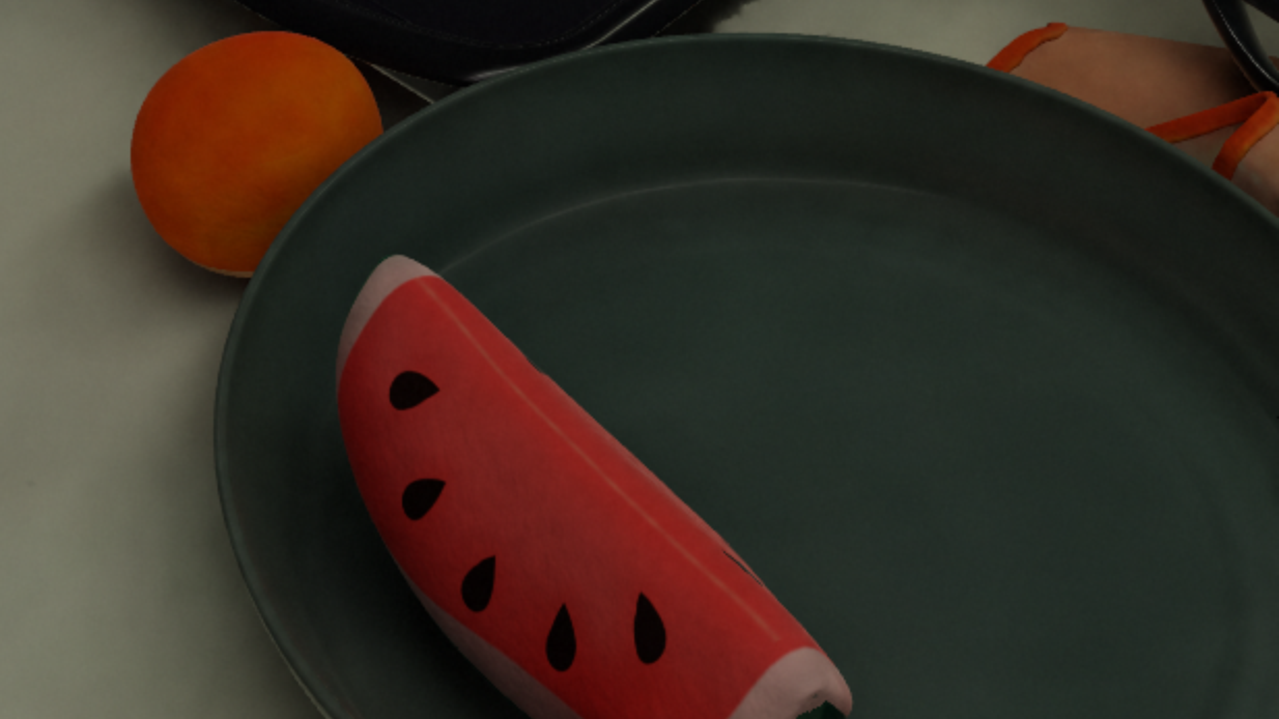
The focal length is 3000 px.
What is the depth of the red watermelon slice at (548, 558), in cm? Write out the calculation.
True size ~ 5.1 cm
Edge pixels: (460, 653), (640, 461)
Size in the image = sqrt((640 - 460)**2 + (653 - 461)**2) = 263 px
Distance = focal length * true size / size in the image = 3000 * 5.1 / 263 = 58.2 cm
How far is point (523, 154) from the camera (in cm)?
67.8
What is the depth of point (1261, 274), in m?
0.658
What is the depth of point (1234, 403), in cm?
65.7
